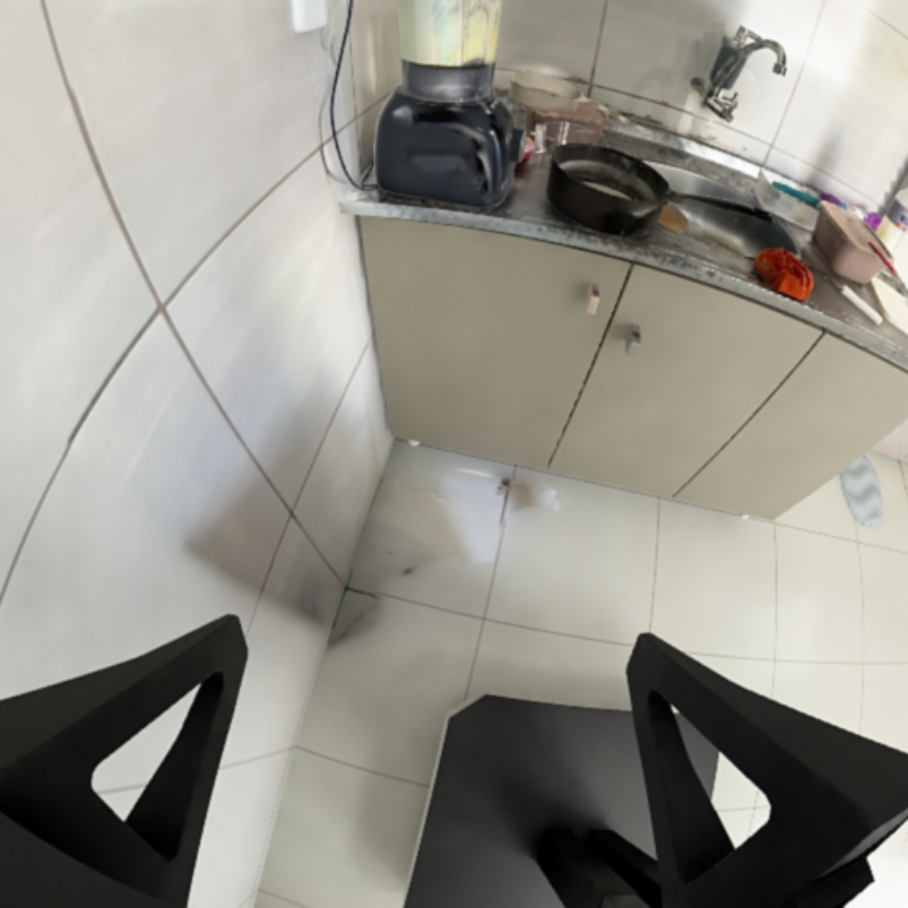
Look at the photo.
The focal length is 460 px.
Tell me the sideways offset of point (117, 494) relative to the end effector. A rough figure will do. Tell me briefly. Maybe 11 in to the left.
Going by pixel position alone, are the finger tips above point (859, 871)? Yes.
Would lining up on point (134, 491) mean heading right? no
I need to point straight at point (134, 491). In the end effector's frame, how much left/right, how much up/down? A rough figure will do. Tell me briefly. Go 11 in to the left and 3 in down.
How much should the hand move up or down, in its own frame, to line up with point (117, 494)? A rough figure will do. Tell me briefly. Move 3 in down.
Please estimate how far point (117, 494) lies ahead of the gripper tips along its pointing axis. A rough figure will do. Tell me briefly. 8 in along the approach axis.
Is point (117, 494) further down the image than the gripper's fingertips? No.
